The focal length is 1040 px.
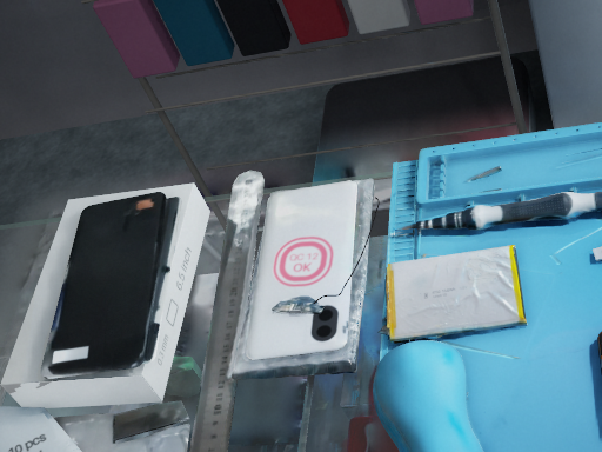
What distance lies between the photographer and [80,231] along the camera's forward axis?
0.803m

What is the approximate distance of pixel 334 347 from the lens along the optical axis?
69.4 cm

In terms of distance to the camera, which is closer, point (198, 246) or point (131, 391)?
point (131, 391)

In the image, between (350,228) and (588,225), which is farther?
(350,228)

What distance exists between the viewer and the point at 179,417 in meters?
0.708

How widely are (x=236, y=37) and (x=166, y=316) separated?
1.170 meters

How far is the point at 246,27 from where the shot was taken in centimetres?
182.5

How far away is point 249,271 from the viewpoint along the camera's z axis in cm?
77.8

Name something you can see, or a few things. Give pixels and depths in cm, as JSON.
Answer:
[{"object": "clear bag", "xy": [321, 363], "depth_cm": 69.3}, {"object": "ruler", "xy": [211, 399], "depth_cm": 71.1}, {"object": "small pointed silvery-blue shard", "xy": [295, 306], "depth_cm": 72.0}, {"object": "black phone panel", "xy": [82, 337], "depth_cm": 72.8}, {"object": "white phone back shell", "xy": [307, 266], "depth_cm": 74.7}, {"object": "silver battery pack", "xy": [414, 300], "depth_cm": 69.7}]

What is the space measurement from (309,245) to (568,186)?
18.8 centimetres

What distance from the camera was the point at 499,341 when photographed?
66.6 cm

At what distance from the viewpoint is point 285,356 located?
704 millimetres

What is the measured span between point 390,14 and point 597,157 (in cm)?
107.5

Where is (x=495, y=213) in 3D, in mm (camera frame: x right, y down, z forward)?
(134, -9, 717)

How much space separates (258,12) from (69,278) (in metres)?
1.106

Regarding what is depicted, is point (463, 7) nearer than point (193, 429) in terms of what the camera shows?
No

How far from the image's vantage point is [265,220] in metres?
0.796

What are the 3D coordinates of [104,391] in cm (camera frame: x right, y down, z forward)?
(-13.7, 11.5, 72.3)
